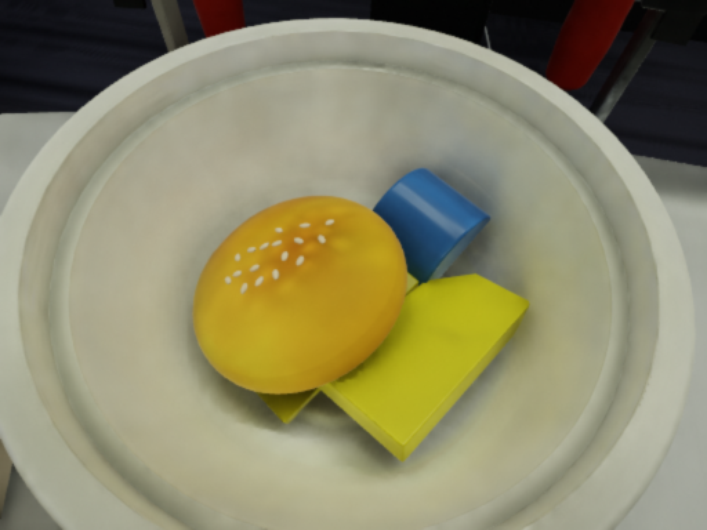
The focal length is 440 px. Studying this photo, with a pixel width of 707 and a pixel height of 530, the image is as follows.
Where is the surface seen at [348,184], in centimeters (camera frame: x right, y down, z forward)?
(-0.2, -3.2, 17.3)

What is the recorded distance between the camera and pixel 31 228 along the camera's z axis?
97mm

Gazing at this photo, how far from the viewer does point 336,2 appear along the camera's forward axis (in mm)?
1596

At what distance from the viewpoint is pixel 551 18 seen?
5.172 ft

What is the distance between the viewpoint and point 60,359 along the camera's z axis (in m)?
0.091

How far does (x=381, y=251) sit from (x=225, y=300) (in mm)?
45

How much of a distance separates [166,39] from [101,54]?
59.28 inches

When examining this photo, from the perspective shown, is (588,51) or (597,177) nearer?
(597,177)

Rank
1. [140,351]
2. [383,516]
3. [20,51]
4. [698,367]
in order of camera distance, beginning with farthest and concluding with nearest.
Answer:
[20,51]
[698,367]
[140,351]
[383,516]

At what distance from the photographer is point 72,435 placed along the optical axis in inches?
3.10

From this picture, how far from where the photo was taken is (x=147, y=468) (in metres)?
0.082

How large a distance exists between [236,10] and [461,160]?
18.6cm

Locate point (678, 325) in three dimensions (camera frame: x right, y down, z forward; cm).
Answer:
(6.7, 1.2, 9.1)

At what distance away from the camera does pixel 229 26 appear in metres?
0.260

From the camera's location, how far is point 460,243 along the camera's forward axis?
14.2 cm

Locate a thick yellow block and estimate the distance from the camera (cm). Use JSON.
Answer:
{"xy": [437, 351], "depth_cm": 12.4}

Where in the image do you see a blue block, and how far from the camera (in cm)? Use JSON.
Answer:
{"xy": [423, 232], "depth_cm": 14.2}

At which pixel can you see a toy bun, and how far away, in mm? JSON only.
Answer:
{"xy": [289, 276], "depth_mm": 119}

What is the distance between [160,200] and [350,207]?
0.058 m

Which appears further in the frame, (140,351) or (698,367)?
(698,367)
